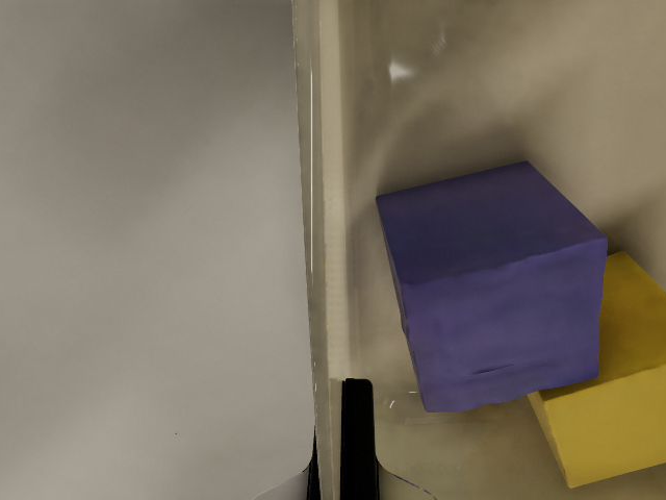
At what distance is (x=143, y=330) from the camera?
261 millimetres

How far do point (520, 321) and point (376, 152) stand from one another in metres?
0.079

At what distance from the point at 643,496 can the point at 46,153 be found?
30.0 cm

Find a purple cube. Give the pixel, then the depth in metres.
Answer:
(520,306), 0.147 metres

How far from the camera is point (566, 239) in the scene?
0.450 feet

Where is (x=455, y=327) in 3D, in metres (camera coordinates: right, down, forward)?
(0.038, 0.024, 0.149)

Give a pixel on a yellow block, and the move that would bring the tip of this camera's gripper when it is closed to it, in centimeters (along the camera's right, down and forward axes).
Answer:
(650,346), offset (10.8, -0.6, 4.0)

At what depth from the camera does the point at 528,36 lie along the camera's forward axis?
0.160 meters

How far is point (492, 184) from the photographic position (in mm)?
174

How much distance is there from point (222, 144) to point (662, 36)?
0.169 m

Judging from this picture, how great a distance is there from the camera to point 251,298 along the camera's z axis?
0.250 metres

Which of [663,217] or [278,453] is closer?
[663,217]

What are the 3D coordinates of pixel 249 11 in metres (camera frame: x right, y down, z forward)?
(-0.031, -0.088, 0.181)

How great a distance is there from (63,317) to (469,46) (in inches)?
9.11

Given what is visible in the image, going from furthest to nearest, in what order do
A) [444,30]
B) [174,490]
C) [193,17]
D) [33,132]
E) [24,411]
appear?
[174,490]
[24,411]
[33,132]
[193,17]
[444,30]

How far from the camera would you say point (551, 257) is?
136 millimetres

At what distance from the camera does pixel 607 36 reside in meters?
0.160

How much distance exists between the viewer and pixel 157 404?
291 millimetres

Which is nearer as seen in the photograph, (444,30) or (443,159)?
(444,30)
